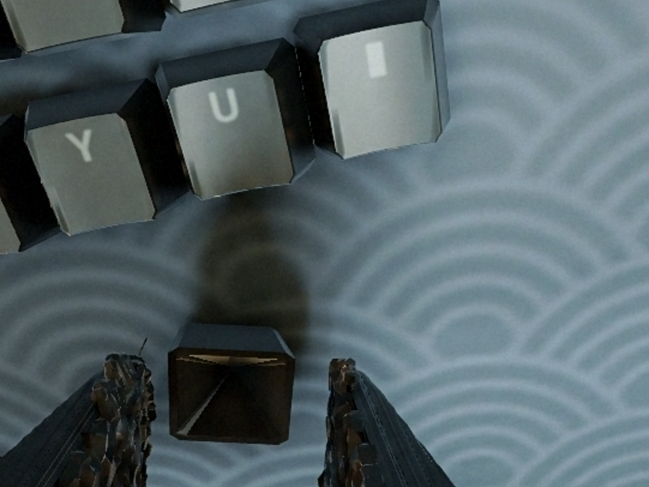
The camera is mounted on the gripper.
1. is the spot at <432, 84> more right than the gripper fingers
Yes
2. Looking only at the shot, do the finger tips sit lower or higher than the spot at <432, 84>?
The finger tips are lower in the shot.
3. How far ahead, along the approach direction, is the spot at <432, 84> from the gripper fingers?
Around 0.7cm to go.
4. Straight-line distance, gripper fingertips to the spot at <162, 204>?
roughly 2.8cm
